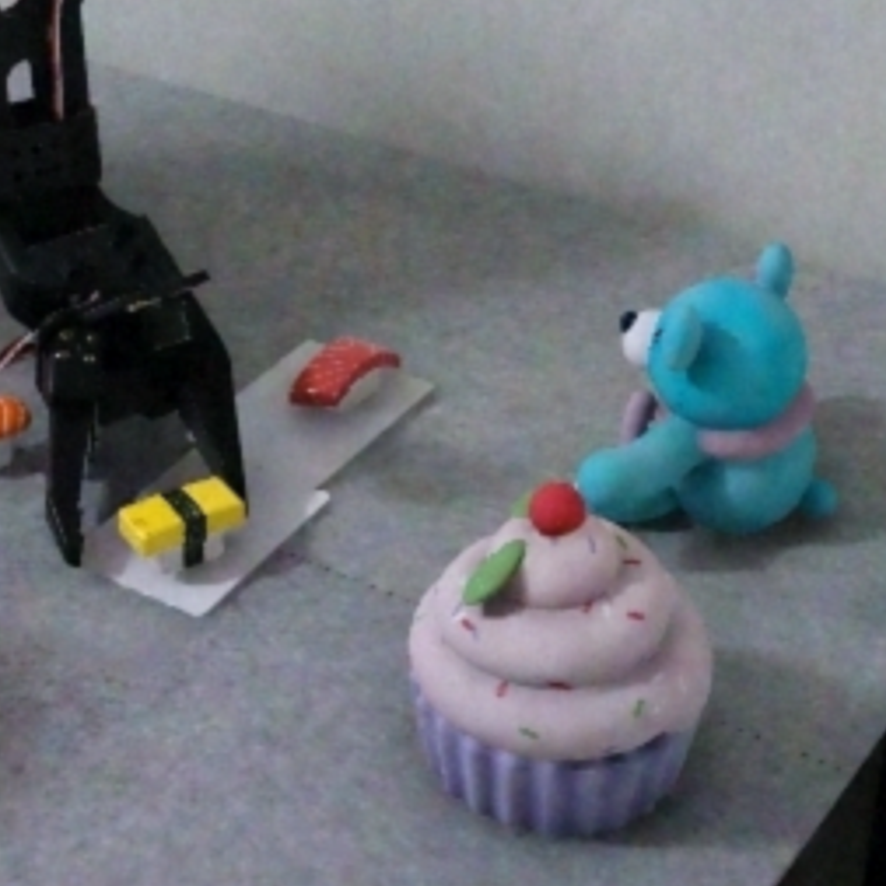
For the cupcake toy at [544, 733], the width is 0.10 m.
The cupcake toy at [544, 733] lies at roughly 0.73 m from the camera.
